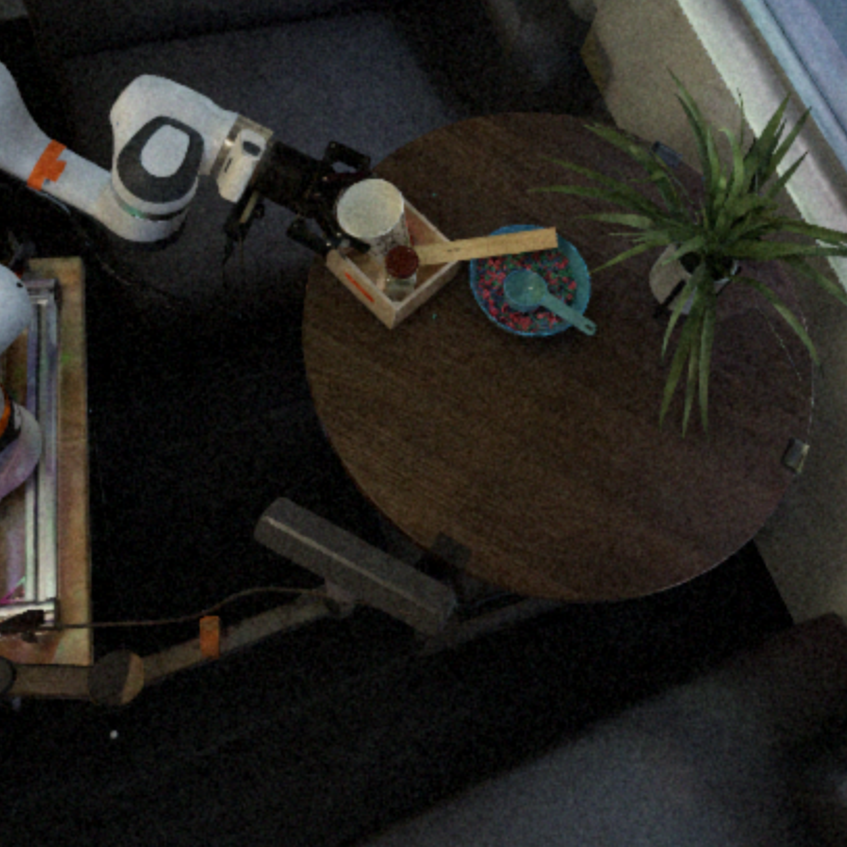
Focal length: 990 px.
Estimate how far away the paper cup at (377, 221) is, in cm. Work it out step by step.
Physical size ≈ 9.6 cm
Opposite edges: (356, 183), (391, 247)
Apparent size = √((391 - 356)² + (247 - 183)²) = 73 px
Depth = focal length × physical size / apparent size = 990 × 9.6 / 73 = 130.2 cm
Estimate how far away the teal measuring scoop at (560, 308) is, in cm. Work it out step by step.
Physical size ≈ 14.4 cm
Opposite edges: (505, 281), (597, 327)
Apparent size = √((597 - 505)² + (327 - 281)²) = 103 px
Depth = focal length × physical size / apparent size = 990 × 14.4 / 103 = 138.4 cm
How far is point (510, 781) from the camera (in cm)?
176.9
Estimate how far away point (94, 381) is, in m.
2.27
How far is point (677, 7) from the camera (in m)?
2.09
